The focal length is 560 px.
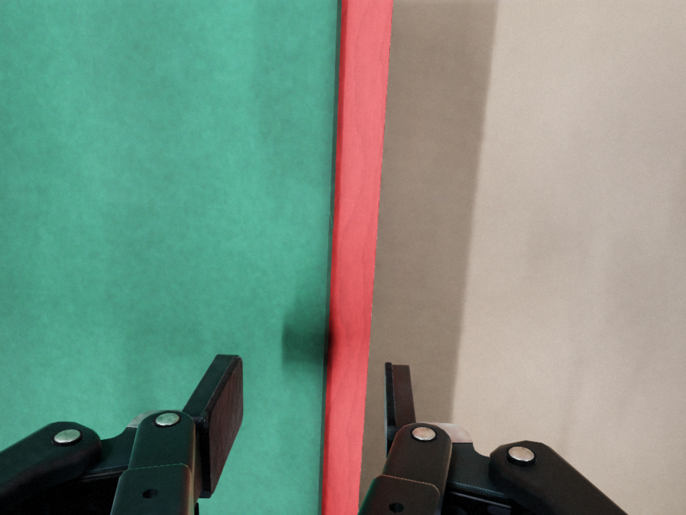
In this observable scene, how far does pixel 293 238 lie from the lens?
181 millimetres

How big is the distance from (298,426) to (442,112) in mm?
144

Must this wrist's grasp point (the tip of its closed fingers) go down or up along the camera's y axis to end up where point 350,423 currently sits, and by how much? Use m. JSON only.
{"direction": "down", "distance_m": 0.020}

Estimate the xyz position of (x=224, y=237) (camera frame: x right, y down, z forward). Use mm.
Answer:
(-39, -7, 182)

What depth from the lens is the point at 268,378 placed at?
0.193 metres

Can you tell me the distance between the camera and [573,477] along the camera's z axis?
0.344 feet

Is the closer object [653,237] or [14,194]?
[14,194]

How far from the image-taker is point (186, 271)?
0.608 ft

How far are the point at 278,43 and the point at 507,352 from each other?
7.06 inches

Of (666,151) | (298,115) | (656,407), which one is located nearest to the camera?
(298,115)

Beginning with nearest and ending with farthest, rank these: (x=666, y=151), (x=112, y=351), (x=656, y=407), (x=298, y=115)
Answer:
(x=298, y=115), (x=112, y=351), (x=666, y=151), (x=656, y=407)

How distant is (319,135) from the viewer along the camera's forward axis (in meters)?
0.172

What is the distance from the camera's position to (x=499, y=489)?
0.109 metres

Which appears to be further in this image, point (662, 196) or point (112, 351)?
point (662, 196)

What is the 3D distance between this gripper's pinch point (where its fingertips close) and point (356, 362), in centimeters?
3.0

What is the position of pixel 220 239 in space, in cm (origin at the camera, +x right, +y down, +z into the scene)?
(-4.0, -0.6, 18.2)

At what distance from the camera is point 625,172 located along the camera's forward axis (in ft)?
0.806

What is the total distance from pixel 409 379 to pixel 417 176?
0.123m

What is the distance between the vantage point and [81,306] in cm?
19.0

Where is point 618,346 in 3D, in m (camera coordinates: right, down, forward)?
(0.131, 0.042, 0.265)

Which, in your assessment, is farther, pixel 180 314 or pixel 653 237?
pixel 653 237

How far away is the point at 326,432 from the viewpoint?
0.661ft

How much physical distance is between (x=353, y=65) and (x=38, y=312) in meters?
0.135

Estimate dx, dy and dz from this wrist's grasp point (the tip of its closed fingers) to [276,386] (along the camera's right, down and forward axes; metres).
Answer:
(-0.015, 0.005, 0.026)

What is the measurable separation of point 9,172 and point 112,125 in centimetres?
3.9

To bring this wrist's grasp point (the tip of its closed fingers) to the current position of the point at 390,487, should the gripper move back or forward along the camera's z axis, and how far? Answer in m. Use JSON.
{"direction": "back", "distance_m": 0.073}

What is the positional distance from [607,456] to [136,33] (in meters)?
0.280
